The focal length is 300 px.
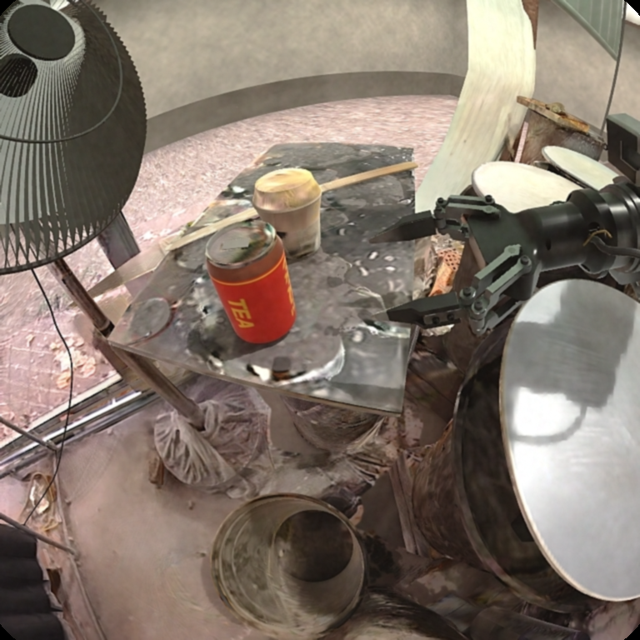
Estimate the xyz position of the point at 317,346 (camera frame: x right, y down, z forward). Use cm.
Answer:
(-0.2, 2.5, 28.4)

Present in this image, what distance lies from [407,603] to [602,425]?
0.620m

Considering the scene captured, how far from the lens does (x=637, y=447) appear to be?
166 mm

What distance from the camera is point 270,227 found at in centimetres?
23.7

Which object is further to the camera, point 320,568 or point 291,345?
point 320,568

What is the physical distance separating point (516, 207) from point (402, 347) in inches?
15.47

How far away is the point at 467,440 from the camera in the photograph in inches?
11.47

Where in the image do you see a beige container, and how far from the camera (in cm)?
[298, 192], 29.1 cm

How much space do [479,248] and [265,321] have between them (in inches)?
7.13

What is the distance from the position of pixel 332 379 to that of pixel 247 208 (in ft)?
1.070

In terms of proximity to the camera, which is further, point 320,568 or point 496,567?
point 320,568

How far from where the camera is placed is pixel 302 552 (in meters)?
0.750

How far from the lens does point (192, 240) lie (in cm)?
40.7

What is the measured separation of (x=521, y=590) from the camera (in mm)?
168

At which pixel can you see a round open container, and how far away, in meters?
[287,567], 0.723 meters

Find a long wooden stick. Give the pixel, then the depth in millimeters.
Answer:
(379, 173), 496 millimeters

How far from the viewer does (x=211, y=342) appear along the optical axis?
295 millimetres

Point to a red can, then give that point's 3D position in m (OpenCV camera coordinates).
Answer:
(250, 302), at (-0.055, -0.014, 0.238)

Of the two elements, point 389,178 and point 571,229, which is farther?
point 389,178

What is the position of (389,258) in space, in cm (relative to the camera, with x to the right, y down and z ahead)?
(8.4, -7.4, 35.5)

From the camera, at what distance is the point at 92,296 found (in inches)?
28.91
